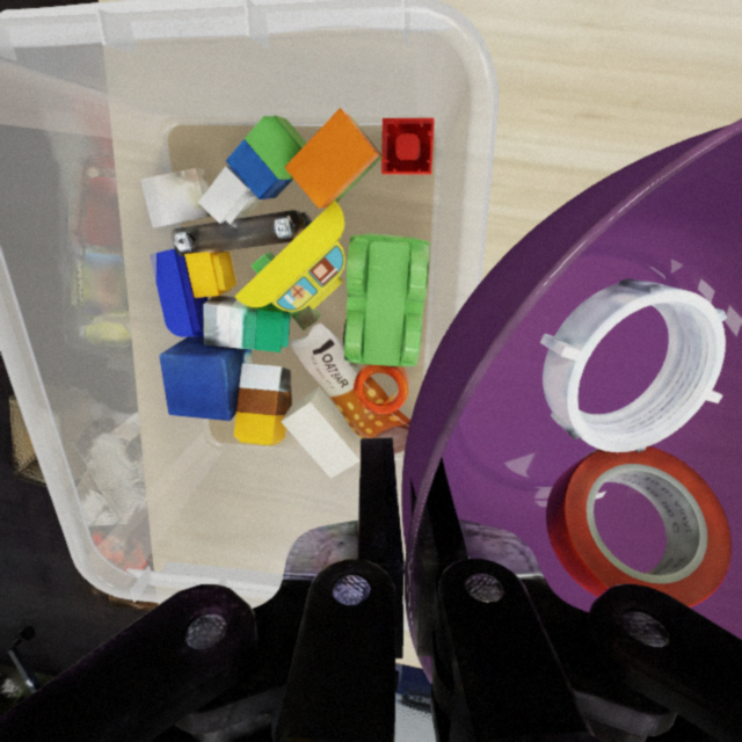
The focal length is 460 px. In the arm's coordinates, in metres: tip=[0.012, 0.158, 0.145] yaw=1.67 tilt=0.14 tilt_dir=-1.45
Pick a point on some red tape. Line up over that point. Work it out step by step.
Red tape: at (661, 482)
Where the gripper would land: (425, 280)
Error right in the picture: about 0.083 m
Error up in the picture: about -0.029 m
Picture right, in the arm's axes = (cos(yaw), sin(yaw)) = (cos(1.67), sin(1.67)) = (-0.099, 0.995)
Picture up, in the arm's axes = (-sin(yaw), cos(yaw)) = (-0.995, -0.099)
Move = error right * picture right + error up * picture up = 0.083 * (-0.099, 0.995) + (-0.029) * (-0.995, -0.099) = (0.021, 0.085) m
Target = tip + move = (0.012, 0.158) + (0.021, 0.085) = (0.033, 0.243) m
Length of the move = sqrt(0.021^2 + 0.085^2) = 0.088 m
Lined up before the move (within 0.02 m)? 0.088 >= 0.02, so no
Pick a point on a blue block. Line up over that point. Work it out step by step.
Blue block: at (193, 387)
Where the gripper would land: (425, 280)
Error right in the picture: about -0.170 m
Error up in the picture: about -0.081 m
Picture right, in the arm's axes = (cos(yaw), sin(yaw)) = (cos(1.67), sin(1.67)) = (-0.099, 0.995)
Picture up, in the arm's axes = (-sin(yaw), cos(yaw)) = (-0.995, -0.099)
Move = error right * picture right + error up * picture up = -0.170 * (-0.099, 0.995) + (-0.081) * (-0.995, -0.099) = (0.097, -0.161) m
Target = tip + move = (0.012, 0.158) + (0.097, -0.161) = (0.109, -0.003) m
Length of the move = sqrt(0.097^2 + (-0.161)^2) = 0.188 m
Lined up before the move (within 0.02 m)? 0.188 >= 0.02, so no
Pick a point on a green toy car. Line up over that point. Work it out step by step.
Green toy car: at (379, 284)
Where the gripper would land: (425, 280)
Error right in the picture: about -0.033 m
Error up in the picture: about -0.005 m
Picture right, in the arm's axes = (cos(yaw), sin(yaw)) = (cos(1.67), sin(1.67)) = (-0.099, 0.995)
Picture up, in the arm's axes = (-sin(yaw), cos(yaw)) = (-0.995, -0.099)
Move = error right * picture right + error up * picture up = -0.033 * (-0.099, 0.995) + (-0.005) * (-0.995, -0.099) = (0.008, -0.032) m
Target = tip + move = (0.012, 0.158) + (0.008, -0.032) = (0.020, 0.126) m
Length of the move = sqrt(0.008^2 + (-0.032)^2) = 0.033 m
Lined up before the move (within 0.02 m)? 0.033 >= 0.02, so no
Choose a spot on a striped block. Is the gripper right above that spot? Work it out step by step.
Striped block: at (266, 409)
Where the gripper would land: (425, 280)
Error right in the picture: about -0.120 m
Error up in the picture: about -0.102 m
Picture right, in the arm's axes = (cos(yaw), sin(yaw)) = (cos(1.67), sin(1.67)) = (-0.099, 0.995)
Picture up, in the arm's axes = (-sin(yaw), cos(yaw)) = (-0.995, -0.099)
Move = error right * picture right + error up * picture up = -0.120 * (-0.099, 0.995) + (-0.102) * (-0.995, -0.099) = (0.113, -0.109) m
Target = tip + move = (0.012, 0.158) + (0.113, -0.109) = (0.125, 0.049) m
Length of the move = sqrt(0.113^2 + (-0.109)^2) = 0.157 m
Lined up (within 0.02 m)? 0.157 >= 0.02, so no
